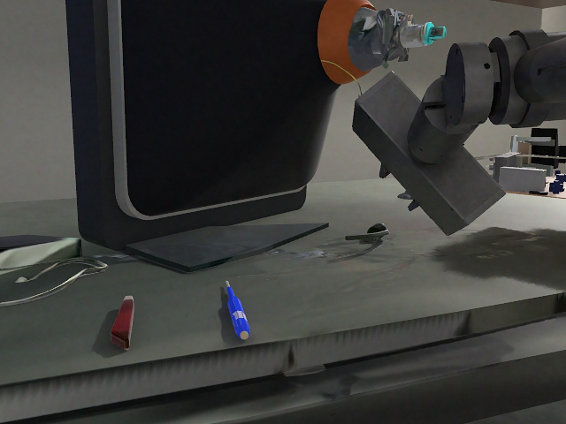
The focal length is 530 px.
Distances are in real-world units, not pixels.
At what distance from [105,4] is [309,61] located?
290 mm

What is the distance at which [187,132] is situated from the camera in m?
0.75

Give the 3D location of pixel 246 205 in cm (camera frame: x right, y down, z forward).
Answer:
(-7.0, -1.3, 101.9)

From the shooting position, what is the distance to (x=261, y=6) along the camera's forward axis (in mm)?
734

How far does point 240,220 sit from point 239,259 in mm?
236

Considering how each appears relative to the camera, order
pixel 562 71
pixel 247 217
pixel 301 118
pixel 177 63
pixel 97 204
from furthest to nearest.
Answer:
pixel 247 217, pixel 301 118, pixel 97 204, pixel 177 63, pixel 562 71

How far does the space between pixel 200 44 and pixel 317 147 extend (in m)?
0.33

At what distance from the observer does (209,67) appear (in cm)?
73.1

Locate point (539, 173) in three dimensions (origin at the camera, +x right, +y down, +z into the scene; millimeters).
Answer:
(386, -58, 803)

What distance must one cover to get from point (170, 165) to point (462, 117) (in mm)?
514

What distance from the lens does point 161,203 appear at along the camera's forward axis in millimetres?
787

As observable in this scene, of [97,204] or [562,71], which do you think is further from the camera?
[97,204]

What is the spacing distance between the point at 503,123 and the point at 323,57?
43.7 centimetres

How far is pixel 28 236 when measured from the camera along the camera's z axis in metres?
0.77

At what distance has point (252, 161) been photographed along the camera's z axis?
83.7 cm

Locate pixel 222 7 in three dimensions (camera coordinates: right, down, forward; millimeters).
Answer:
(-83, -279, 727)

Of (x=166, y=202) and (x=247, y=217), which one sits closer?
(x=166, y=202)

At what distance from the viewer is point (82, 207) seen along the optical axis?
31.92 inches

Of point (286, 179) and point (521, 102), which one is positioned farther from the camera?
point (286, 179)

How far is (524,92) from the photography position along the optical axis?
0.30 metres

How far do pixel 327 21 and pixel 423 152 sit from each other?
1.181 ft

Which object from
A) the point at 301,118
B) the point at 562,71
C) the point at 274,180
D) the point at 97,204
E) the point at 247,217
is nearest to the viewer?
the point at 562,71

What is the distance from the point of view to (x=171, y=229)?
0.88 m
